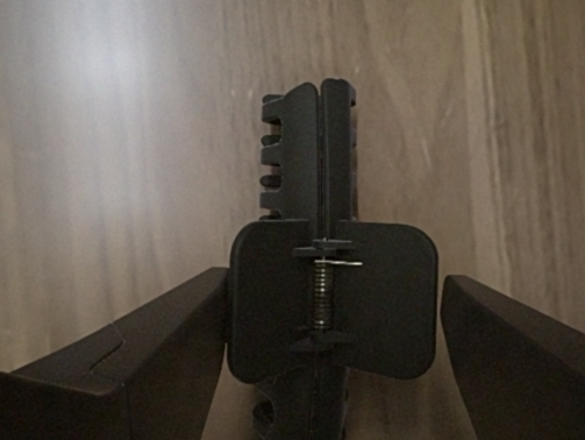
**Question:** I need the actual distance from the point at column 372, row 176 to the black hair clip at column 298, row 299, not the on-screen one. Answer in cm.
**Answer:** A straight line from the point at column 372, row 176 to the black hair clip at column 298, row 299 would be 5.9 centimeters long.

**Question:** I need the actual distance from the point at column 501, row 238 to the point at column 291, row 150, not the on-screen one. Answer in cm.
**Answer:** A straight line from the point at column 501, row 238 to the point at column 291, row 150 would be 8.4 centimeters long.

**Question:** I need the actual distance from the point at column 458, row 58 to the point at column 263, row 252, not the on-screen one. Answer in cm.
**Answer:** A straight line from the point at column 458, row 58 to the point at column 263, row 252 would be 10.1 centimeters long.

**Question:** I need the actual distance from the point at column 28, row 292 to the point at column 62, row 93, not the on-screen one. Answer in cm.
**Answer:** A straight line from the point at column 28, row 292 to the point at column 62, row 93 would be 5.8 centimeters long.

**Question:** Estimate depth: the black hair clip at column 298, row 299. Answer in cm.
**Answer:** The black hair clip at column 298, row 299 has a depth from the camera of 11.8 centimeters.

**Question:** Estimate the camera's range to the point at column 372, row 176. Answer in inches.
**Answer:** In camera coordinates, the point at column 372, row 176 has a depth of 6.4 inches.

